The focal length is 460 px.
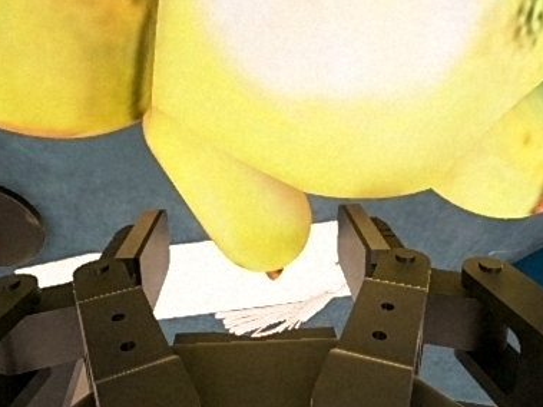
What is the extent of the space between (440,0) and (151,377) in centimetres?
9.1

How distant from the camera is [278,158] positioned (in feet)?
0.404

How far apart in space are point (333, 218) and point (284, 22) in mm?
186

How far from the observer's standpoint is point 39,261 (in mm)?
290

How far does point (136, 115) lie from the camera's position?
133 millimetres

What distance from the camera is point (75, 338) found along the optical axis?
0.110m

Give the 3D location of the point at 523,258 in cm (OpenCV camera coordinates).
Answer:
(16.2, 3.3, 30.2)

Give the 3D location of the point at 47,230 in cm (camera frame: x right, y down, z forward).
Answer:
(-13.2, 1.4, 27.2)

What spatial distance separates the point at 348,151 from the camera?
11.6cm

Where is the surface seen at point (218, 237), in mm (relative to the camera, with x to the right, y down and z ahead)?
(-16, 9, 139)

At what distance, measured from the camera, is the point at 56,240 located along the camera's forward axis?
0.912 ft

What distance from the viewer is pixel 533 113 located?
0.116 metres

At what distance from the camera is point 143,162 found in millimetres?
242

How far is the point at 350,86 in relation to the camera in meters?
0.103
